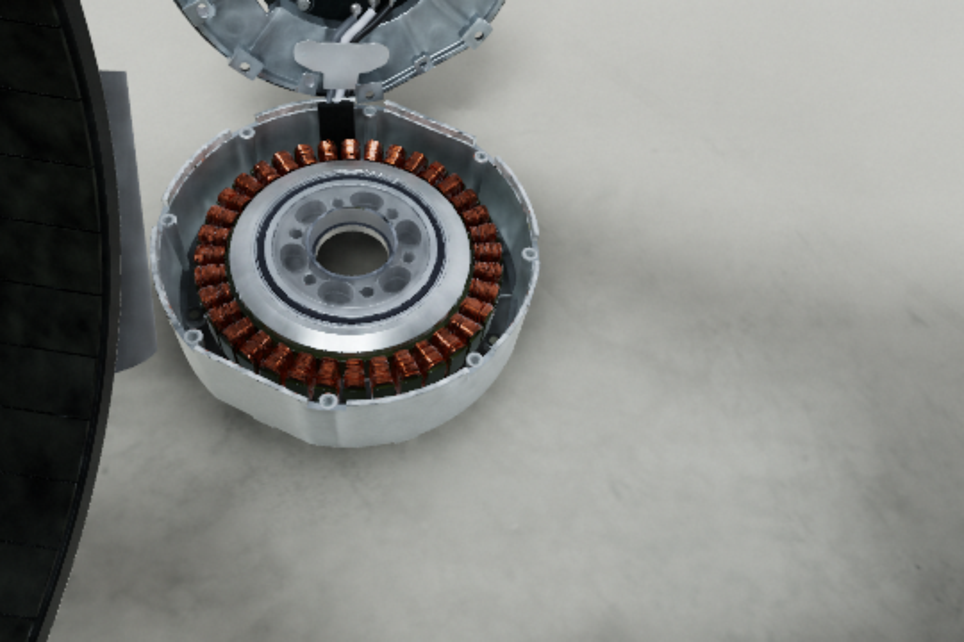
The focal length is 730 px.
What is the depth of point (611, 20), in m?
0.284
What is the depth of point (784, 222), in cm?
23.8
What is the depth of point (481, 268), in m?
0.187
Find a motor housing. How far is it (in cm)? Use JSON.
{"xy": [234, 295], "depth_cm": 17.8}
